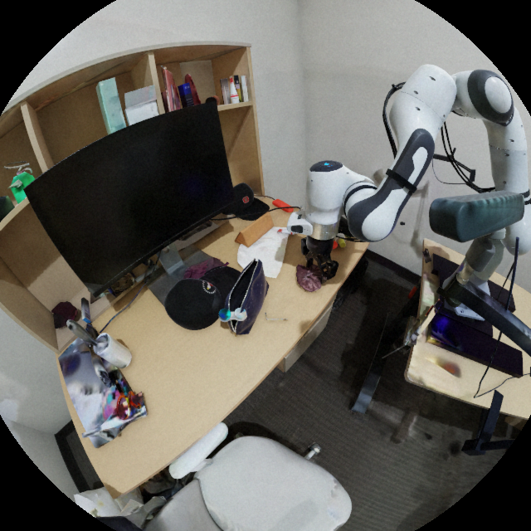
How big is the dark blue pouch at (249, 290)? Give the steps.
True size ≈ 18.6 cm
Edge pixels: (230, 329), (262, 264)
Size in pixels = √((262 - 230)² + (329 - 264)²) = 72 px
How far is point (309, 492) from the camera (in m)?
0.379
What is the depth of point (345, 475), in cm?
65.2
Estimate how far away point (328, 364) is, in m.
1.146
